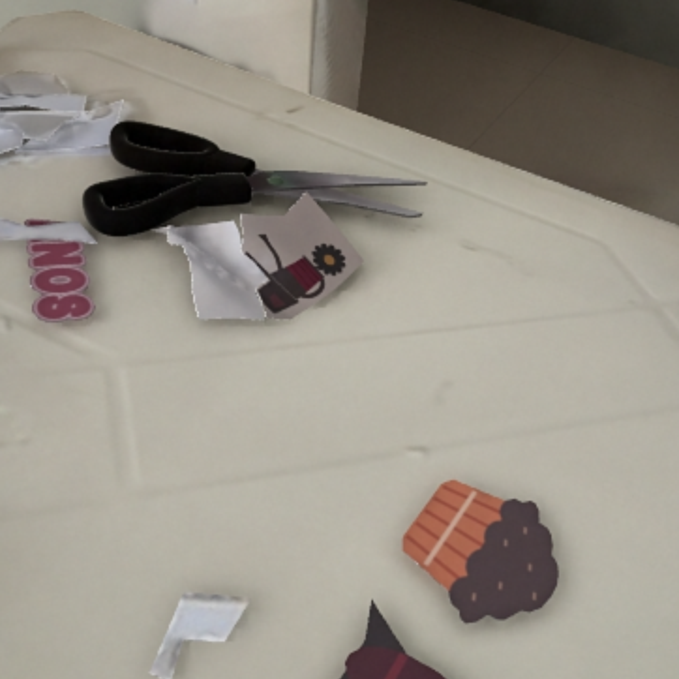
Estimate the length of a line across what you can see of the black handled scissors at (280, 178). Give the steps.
Physical span ≈ 13.0 cm
Edges: (114, 178), (401, 178)
Span in the image = 401 − 114 = 287 px
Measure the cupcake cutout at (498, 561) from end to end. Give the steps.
Physical span ≈ 4.9 cm
Edges: (437, 489), (539, 609)
Span in the image = √((539 − 437)² + (609 − 489)²) = 157 px
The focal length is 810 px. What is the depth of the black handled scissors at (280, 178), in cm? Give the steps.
Distance from the camera = focal length × physical span / span in the image = 810 × 13.0 / 287 = 36.7 cm
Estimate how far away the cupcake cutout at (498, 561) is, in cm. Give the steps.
Distance from the camera = focal length × physical span / span in the image = 810 × 4.9 / 157 = 25.3 cm
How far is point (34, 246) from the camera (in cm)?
32.2
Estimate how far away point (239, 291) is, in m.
0.321
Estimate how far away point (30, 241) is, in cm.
32.5
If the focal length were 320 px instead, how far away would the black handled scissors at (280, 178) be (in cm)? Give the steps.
Distance from the camera = focal length × physical span / span in the image = 320 × 13.0 / 287 = 14.5 cm
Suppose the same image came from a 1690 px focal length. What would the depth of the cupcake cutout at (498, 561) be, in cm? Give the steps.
Distance from the camera = focal length × physical span / span in the image = 1690 × 4.9 / 157 = 52.7 cm
